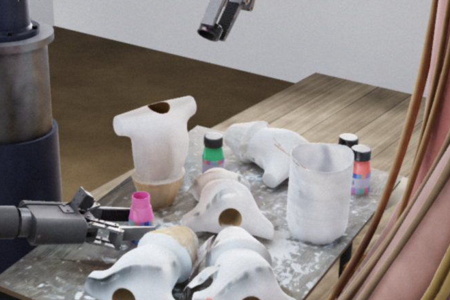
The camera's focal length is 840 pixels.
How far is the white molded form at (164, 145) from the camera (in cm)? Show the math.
True span ≈ 15.2 cm
Edges: (150, 104), (179, 187)
Apparent span = √((179 - 150)² + (187 - 104)²) = 88 px
Distance from the camera = focal length · true span / apparent span = 840 · 15.2 / 88 = 145.1 cm
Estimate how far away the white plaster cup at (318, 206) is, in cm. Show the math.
True span ≈ 16.1 cm
Edges: (316, 243), (323, 143)
Apparent span = √((323 - 316)² + (243 - 143)²) = 100 px
Distance from the camera = focal length · true span / apparent span = 840 · 16.1 / 100 = 135.2 cm
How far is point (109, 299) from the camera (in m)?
1.138
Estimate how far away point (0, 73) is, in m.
1.546
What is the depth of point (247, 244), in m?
1.185
